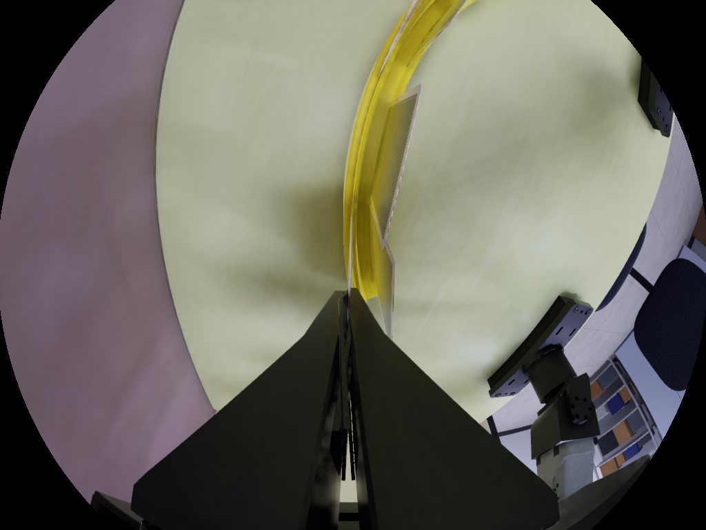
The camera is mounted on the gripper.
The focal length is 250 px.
From the camera's point of view, is the spot at column 471, row 335 more than 0.2 metres away? Yes or no?

Yes.

Please determine whether the spot at column 440, row 283 is closer to the camera than the spot at column 498, row 212. Yes or no?

No.

For this image, determine the depth of the spot at column 176, row 226.

It's 0.184 metres away.

